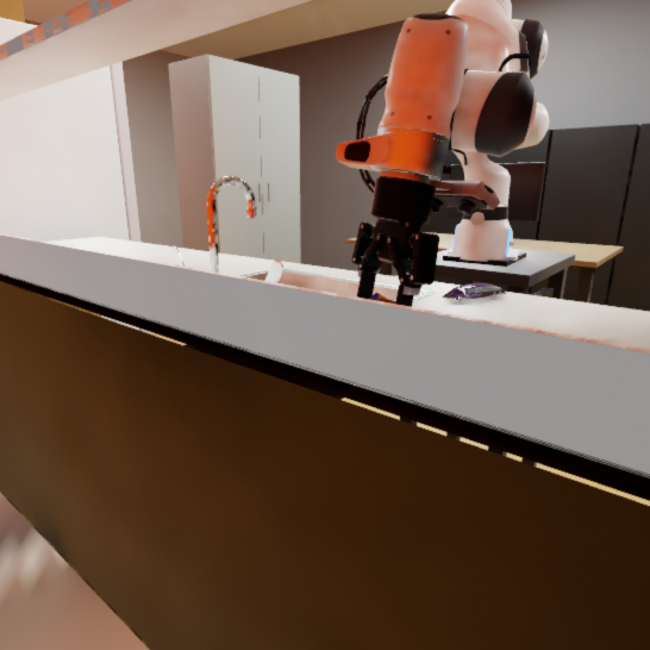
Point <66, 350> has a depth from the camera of 1.091 m.
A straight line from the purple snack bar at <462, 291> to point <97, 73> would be 1.791 m long.
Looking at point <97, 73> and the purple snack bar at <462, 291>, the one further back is point <97, 73>.
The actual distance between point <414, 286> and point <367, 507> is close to 0.284 m.
